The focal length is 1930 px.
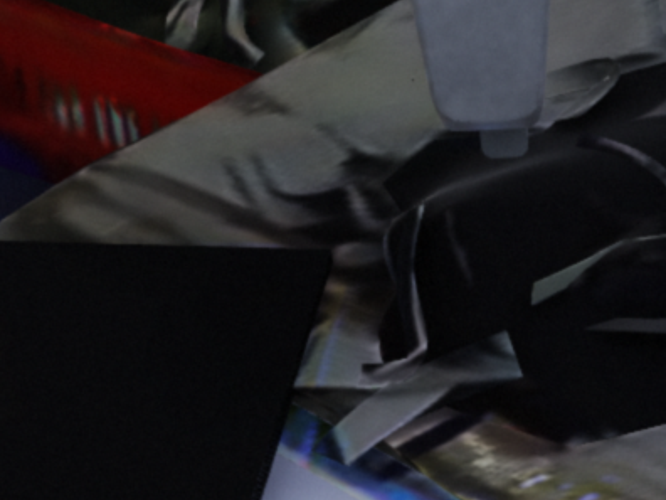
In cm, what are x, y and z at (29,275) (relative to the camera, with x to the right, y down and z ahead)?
(-13.0, 1.1, 85.0)

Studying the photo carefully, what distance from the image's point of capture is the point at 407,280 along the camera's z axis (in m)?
0.79

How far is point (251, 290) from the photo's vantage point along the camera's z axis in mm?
823

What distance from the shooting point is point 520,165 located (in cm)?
86.0

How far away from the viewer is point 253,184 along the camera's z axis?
0.91 metres

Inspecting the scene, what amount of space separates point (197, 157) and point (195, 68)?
40.2cm

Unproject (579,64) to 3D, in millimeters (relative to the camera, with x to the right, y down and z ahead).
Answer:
(122, -92, 950)

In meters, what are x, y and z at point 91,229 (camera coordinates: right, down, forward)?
(-0.109, -0.009, 0.887)

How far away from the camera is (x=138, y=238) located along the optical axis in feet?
2.88

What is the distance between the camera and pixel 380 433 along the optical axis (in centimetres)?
73.9

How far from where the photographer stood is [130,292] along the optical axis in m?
0.83

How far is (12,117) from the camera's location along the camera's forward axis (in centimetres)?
149.5

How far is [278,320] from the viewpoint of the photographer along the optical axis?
80.3 cm

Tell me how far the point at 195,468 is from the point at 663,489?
0.570 ft
